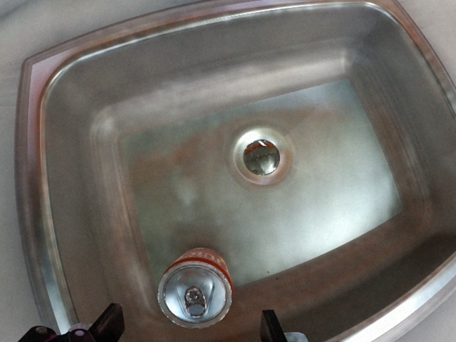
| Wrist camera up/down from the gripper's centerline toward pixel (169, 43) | up |
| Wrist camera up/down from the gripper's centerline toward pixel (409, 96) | up |
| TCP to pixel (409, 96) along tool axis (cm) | 10 |
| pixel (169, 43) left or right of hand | left |
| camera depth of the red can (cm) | 15 |
